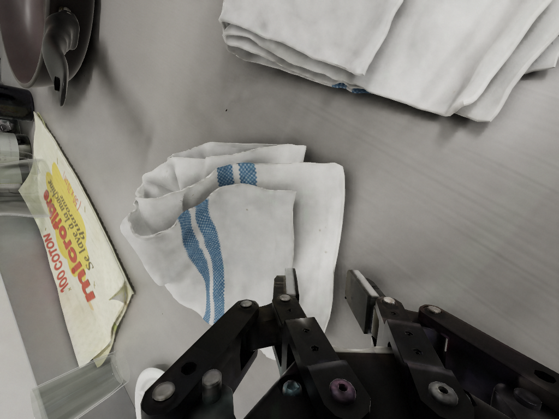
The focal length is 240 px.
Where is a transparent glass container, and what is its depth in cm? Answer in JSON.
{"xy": [30, 187], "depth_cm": 51.1}
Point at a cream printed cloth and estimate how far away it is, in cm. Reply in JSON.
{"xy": [88, 310], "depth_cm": 49.0}
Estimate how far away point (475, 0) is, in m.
0.111
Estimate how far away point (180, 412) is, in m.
0.065
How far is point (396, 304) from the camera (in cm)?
11.8
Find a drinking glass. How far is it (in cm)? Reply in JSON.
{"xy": [65, 403], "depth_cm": 35.1}
